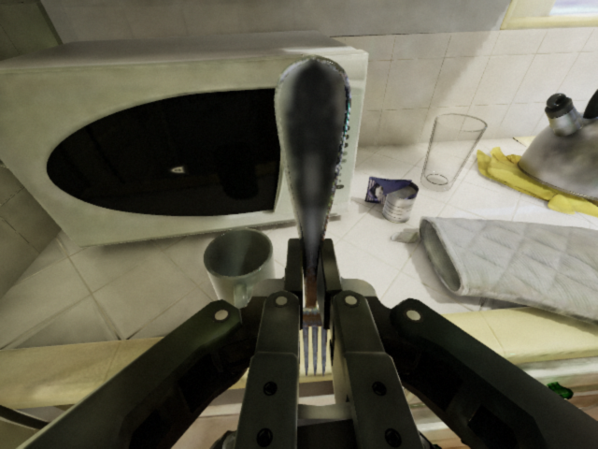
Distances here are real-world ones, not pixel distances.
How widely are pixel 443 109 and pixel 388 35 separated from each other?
24.4 centimetres

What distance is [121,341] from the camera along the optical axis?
12.44 inches

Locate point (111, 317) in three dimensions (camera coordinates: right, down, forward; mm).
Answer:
(-252, 125, 345)

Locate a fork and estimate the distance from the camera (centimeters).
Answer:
[318, 87], 7.5 centimeters

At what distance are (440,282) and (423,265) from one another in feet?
0.113

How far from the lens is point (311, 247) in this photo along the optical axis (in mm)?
115

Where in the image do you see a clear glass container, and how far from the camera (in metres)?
(437, 168), 0.511 metres

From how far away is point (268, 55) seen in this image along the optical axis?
313mm

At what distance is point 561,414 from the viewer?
5.6 centimetres

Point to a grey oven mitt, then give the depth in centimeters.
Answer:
(455, 247), 35.7 centimeters

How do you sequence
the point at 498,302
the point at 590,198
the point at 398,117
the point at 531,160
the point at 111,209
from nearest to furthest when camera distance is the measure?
1. the point at 498,302
2. the point at 111,209
3. the point at 590,198
4. the point at 531,160
5. the point at 398,117

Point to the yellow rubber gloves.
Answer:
(503,164)

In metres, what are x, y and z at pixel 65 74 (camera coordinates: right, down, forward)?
(-0.242, -0.156, 0.266)

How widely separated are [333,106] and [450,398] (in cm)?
9.7

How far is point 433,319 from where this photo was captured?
0.255ft

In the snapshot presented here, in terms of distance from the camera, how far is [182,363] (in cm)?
6.7

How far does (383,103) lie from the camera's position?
0.643 metres

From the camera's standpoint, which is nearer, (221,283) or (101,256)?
(221,283)

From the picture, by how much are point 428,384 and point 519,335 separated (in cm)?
33.3

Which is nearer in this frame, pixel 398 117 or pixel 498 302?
pixel 498 302

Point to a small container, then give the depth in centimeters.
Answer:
(403,203), 44.3 centimeters

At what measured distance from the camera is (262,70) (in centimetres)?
29.4
